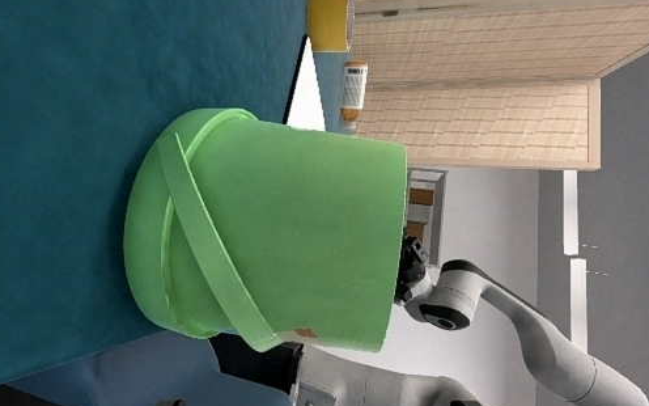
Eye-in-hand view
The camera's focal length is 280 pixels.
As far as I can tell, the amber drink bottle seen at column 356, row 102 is 75.9 centimetres from the camera.
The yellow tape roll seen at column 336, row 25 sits 35.7 centimetres from the camera.
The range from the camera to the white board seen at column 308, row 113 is 40.3 centimetres.
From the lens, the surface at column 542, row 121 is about 122.5 centimetres away.
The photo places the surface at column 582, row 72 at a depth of 118.6 centimetres.
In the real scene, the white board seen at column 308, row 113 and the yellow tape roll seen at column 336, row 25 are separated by 11.3 centimetres, point to point.
